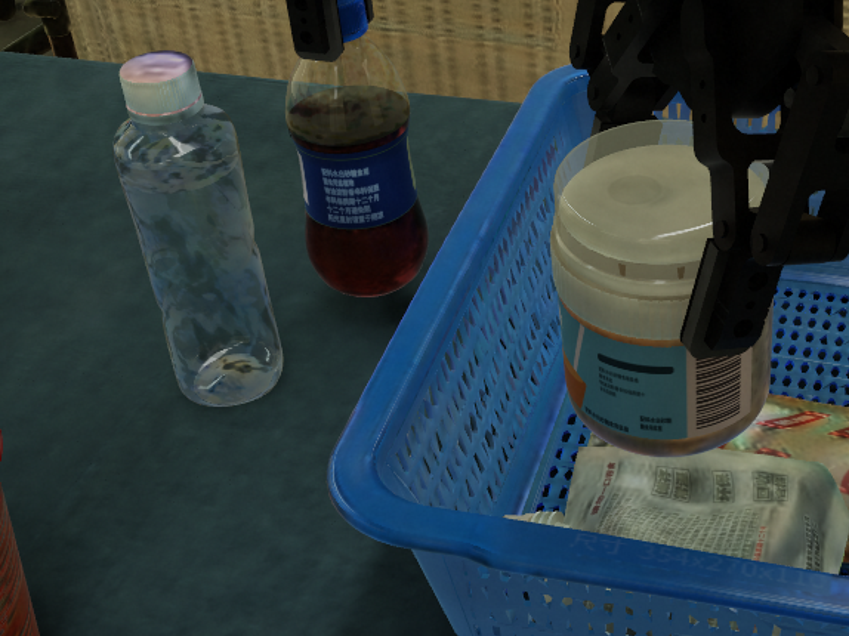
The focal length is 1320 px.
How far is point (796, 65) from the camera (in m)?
0.353
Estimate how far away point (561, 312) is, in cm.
42.0
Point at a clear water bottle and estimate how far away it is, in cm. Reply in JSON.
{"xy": [179, 232], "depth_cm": 58.8}
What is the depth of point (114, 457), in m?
0.631
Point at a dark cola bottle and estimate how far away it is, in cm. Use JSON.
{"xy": [355, 231], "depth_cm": 65.7}
